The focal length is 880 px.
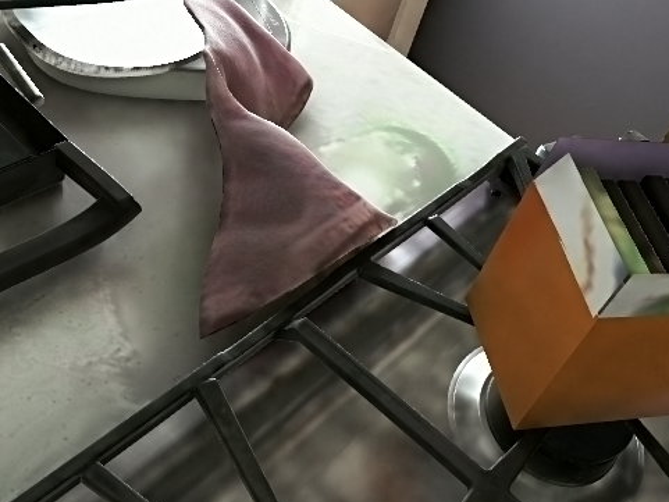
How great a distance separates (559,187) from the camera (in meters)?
0.427

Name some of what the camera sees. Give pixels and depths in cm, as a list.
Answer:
- pink cloth [262,255]: 49.3 cm

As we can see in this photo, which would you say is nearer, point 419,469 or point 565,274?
point 565,274

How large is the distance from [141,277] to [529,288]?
0.751 feet

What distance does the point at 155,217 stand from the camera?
1.844ft

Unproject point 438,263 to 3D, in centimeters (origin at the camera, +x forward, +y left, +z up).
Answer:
(59.4, -7.1, -0.9)

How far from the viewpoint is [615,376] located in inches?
17.39

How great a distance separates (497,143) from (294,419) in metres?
0.306

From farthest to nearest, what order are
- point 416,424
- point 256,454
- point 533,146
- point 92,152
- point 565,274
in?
point 533,146, point 92,152, point 256,454, point 416,424, point 565,274

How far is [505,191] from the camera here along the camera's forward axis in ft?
2.148

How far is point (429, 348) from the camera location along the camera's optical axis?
58.3 centimetres

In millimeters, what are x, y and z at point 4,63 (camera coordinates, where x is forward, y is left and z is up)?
(577, 209, 120)

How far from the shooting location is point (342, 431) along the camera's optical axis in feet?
1.724

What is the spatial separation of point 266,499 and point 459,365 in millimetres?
209

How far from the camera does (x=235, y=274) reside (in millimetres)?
490

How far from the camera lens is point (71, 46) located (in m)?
0.601

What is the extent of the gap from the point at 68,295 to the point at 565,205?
0.280m

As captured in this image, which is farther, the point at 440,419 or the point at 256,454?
the point at 440,419
